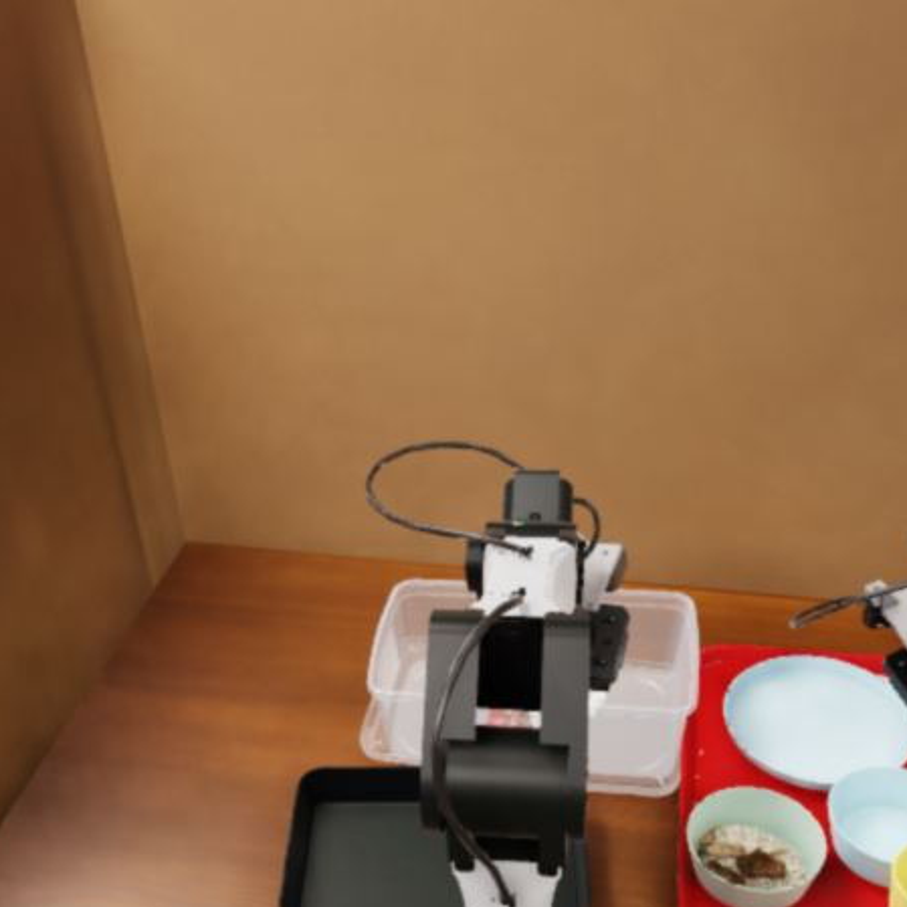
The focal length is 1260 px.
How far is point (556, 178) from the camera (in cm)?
124.0
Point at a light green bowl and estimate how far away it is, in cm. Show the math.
Location: (752, 811)
Endpoints: (691, 850), (825, 850)
Apparent size = 825 - 691 = 134 px
True size ≈ 11.6 cm
Distance = focal length * true size / apparent size = 1260 * 11.6 / 134 = 109.1 cm
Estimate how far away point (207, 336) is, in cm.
143.4
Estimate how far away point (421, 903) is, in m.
1.127
